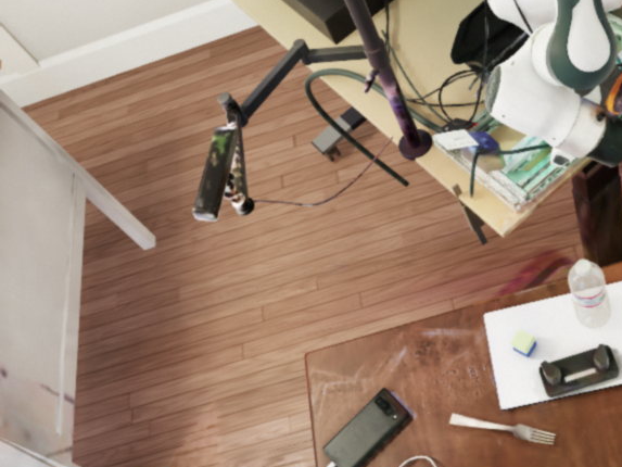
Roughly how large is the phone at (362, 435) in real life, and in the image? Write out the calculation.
Physical span ≈ 16.6 cm
Endpoints: (334, 464), (398, 400)
Span in pixels = √((398 − 334)² + (464 − 400)²) = 91 px
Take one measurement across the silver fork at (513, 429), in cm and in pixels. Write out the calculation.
Physical span ≈ 18.2 cm
Endpoints: (451, 416), (548, 437)
Span in pixels = √((548 − 451)² + (437 − 416)²) = 99 px
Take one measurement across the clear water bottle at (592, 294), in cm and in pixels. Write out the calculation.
Physical span ≈ 6.3 cm
Endpoints: (572, 299), (607, 292)
Span in pixels = √((607 − 572)² + (299 − 292)²) = 36 px
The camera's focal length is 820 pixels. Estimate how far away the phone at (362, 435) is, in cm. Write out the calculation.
Depth = focal length × physical span ÷ span in pixels = 820 × 16.6 ÷ 91 = 149.6 cm
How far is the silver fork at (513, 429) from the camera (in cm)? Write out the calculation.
Depth = focal length × physical span ÷ span in pixels = 820 × 18.2 ÷ 99 = 150.7 cm
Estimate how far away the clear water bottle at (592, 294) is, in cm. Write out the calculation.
Depth = focal length × physical span ÷ span in pixels = 820 × 6.3 ÷ 36 = 143.5 cm
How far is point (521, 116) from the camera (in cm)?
121.4
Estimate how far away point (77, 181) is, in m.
2.61
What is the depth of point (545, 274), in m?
2.49
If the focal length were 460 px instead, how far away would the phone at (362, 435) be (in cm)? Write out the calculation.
Depth = focal length × physical span ÷ span in pixels = 460 × 16.6 ÷ 91 = 83.9 cm
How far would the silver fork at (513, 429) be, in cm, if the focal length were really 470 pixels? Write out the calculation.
Depth = focal length × physical span ÷ span in pixels = 470 × 18.2 ÷ 99 = 86.4 cm
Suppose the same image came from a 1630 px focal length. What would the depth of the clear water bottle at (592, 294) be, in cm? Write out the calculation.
Depth = focal length × physical span ÷ span in pixels = 1630 × 6.3 ÷ 36 = 285.2 cm
